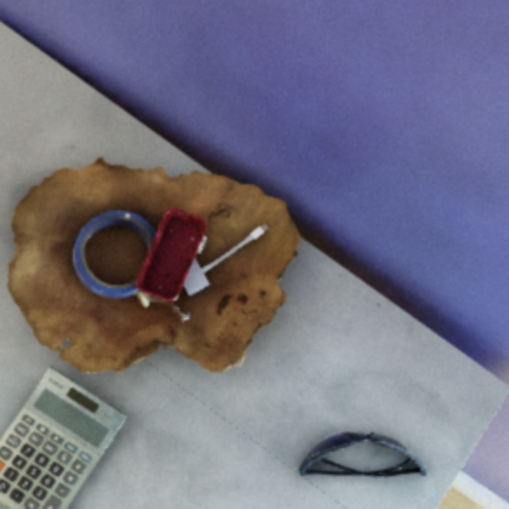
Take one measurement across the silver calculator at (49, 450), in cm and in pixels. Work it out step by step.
Real size ~ 9.9 cm
Edge pixels: (11, 423), (88, 477)
Size in the image = sqrt((88 - 11)**2 + (477 - 423)**2) = 94 px
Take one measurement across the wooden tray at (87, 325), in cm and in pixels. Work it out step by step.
Real size ~ 29.4 cm
Edge pixels: (15, 253), (284, 292)
Size in the image = sqrt((284 - 15)**2 + (292 - 253)**2) = 272 px
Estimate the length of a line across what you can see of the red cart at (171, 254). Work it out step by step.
Real size ~ 10.8 cm
Edge pixels: (162, 303), (181, 210)
Size in the image = sqrt((181 - 162)**2 + (303 - 210)**2) = 95 px
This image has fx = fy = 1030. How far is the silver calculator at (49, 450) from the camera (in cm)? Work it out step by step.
Distance from the camera = focal length * real size / size in the image = 1030 * 9.9 / 94 = 108.5 cm
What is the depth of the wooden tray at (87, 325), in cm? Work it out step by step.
Distance from the camera = focal length * real size / size in the image = 1030 * 29.4 / 272 = 111.3 cm
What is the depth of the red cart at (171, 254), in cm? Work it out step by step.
Distance from the camera = focal length * real size / size in the image = 1030 * 10.8 / 95 = 117.1 cm
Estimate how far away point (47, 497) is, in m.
1.062
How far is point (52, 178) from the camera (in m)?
1.151
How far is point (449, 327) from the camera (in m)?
1.240
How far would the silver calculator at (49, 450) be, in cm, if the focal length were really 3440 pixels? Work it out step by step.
Distance from the camera = focal length * real size / size in the image = 3440 * 9.9 / 94 = 362.3 cm
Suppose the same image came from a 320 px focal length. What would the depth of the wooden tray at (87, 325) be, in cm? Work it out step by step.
Distance from the camera = focal length * real size / size in the image = 320 * 29.4 / 272 = 34.6 cm
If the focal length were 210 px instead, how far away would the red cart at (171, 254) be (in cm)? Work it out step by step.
Distance from the camera = focal length * real size / size in the image = 210 * 10.8 / 95 = 23.9 cm
